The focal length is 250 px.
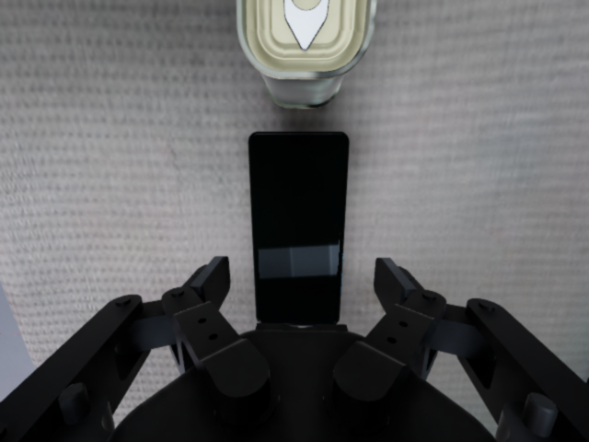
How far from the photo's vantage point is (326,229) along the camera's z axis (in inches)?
7.73

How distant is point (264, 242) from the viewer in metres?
0.200

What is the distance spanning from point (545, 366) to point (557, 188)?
0.750 ft

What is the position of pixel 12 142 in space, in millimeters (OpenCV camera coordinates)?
(-242, -67, 213)

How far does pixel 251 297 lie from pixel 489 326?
0.663 feet

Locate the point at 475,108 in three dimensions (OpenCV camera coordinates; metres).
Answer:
(0.145, -0.090, 0.199)

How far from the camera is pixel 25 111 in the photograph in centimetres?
20.6

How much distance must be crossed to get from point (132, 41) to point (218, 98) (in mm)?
75

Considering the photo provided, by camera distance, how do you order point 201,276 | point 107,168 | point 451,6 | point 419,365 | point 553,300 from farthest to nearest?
1. point 553,300
2. point 107,168
3. point 451,6
4. point 201,276
5. point 419,365

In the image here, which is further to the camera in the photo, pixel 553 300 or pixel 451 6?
pixel 553 300

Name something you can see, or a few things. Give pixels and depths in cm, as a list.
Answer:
- black smartphone (297, 182): 18.7 cm

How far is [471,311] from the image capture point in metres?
0.090

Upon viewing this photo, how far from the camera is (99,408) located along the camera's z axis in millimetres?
63

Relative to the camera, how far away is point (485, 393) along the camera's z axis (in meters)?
0.081

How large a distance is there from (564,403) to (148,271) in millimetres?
276

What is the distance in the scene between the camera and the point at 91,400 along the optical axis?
6.5cm

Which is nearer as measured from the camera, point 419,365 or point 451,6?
point 419,365

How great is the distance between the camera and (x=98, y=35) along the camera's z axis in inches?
7.51
